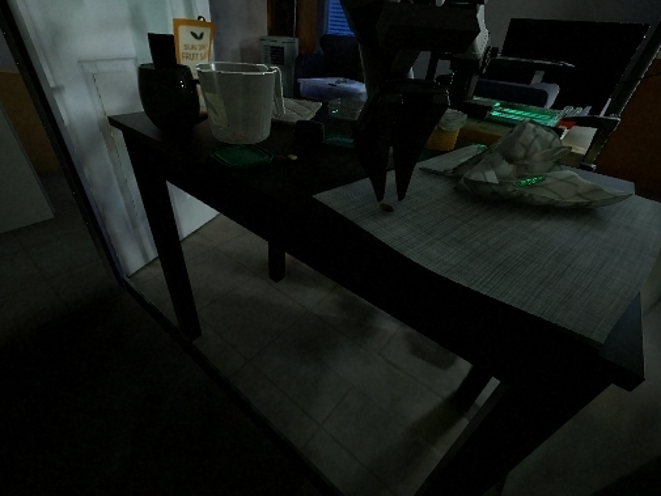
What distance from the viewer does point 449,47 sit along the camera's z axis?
0.31 metres

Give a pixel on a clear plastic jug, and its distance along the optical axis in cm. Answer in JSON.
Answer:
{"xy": [233, 96], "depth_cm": 49.7}

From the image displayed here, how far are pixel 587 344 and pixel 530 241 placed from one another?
14.9 cm

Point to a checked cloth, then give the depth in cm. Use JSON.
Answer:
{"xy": [554, 189], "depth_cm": 45.1}

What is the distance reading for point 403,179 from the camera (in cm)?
38.8

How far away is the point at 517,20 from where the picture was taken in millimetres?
1088

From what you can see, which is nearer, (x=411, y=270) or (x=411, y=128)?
(x=411, y=270)

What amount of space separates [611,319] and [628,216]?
26.8 centimetres

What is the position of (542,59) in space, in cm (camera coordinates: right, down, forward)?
(72.1, -64.9, 110.4)

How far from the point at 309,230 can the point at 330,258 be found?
0.05 m

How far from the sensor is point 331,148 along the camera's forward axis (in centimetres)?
58.7

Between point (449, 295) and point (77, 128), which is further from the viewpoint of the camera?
point (77, 128)

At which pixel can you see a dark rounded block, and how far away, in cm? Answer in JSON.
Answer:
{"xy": [314, 132], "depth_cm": 56.1}

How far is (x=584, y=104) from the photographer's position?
112.3 centimetres

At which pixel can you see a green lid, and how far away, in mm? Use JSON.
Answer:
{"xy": [241, 161], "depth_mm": 491}

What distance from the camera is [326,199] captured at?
41.5 centimetres

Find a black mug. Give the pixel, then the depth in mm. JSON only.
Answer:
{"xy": [174, 98], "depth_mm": 549}

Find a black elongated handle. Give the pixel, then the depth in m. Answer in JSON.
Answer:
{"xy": [166, 54], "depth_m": 0.514}

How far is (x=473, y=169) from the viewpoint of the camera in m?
0.46

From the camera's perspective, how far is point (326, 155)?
55.8 cm

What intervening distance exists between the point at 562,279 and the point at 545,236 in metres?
0.09

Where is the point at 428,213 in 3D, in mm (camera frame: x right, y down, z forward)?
(125, -45, 408)

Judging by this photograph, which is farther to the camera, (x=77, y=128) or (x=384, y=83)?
(x=77, y=128)
